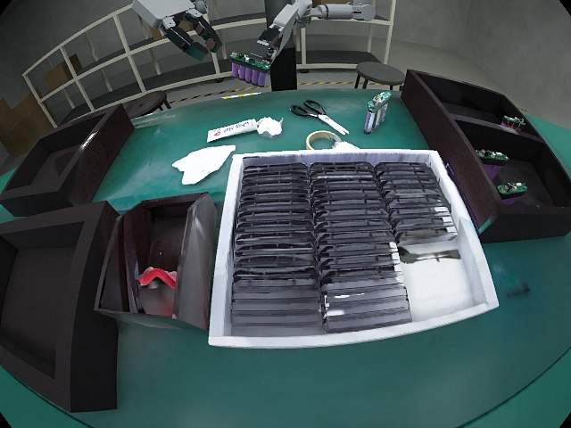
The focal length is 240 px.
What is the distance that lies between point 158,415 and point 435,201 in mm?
620

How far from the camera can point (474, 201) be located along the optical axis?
0.370 metres

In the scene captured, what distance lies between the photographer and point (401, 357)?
29.4 cm

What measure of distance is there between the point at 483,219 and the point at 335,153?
32.3cm

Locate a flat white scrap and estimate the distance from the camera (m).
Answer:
(198, 166), 0.536 m

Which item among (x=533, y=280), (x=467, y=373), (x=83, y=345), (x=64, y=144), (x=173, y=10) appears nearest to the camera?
(x=83, y=345)

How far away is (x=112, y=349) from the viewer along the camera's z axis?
0.297 metres

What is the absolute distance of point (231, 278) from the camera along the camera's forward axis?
0.351 m

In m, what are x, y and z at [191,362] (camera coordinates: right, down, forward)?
(-0.149, 0.234, 0.307)

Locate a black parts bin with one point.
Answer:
(162, 223)

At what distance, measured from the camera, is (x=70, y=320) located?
0.758ft

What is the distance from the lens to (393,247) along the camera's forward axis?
0.352m

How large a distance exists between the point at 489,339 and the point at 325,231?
14.84 inches

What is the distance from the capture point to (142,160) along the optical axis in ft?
1.919

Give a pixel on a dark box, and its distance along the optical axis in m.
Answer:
(77,156), 0.458 m

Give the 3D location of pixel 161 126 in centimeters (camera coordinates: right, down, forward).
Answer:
(-40.7, -28.7, 67.5)

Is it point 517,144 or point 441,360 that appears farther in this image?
point 517,144

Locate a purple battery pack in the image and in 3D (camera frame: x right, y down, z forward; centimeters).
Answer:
(240,59), at (-11.9, -40.8, 53.2)

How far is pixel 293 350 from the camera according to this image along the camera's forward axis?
1.039 ft

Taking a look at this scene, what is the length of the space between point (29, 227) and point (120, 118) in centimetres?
44.5

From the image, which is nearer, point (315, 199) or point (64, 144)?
point (315, 199)
